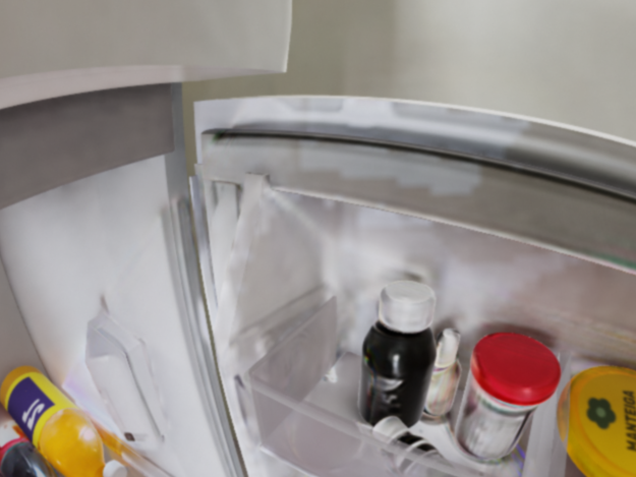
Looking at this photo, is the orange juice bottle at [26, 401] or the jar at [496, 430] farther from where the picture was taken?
the orange juice bottle
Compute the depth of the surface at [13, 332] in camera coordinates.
roughly 49.5 cm
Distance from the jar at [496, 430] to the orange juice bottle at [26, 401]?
roughly 59.3 cm
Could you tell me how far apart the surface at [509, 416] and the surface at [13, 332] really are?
roughly 70.3 cm
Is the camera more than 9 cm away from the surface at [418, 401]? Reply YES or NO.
YES
